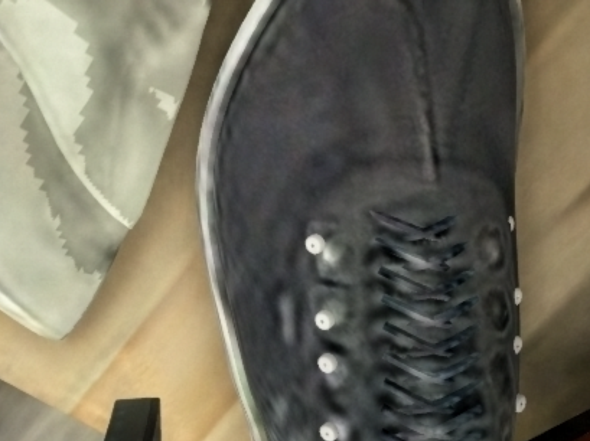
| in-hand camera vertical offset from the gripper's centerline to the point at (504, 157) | 28 millimetres up. |
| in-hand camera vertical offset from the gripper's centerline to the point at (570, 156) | 20 millimetres up. |
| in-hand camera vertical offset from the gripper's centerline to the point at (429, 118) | 39 millimetres up. |
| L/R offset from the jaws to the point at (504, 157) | 34 millimetres right. |
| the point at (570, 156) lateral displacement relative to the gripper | 66 millimetres right. |
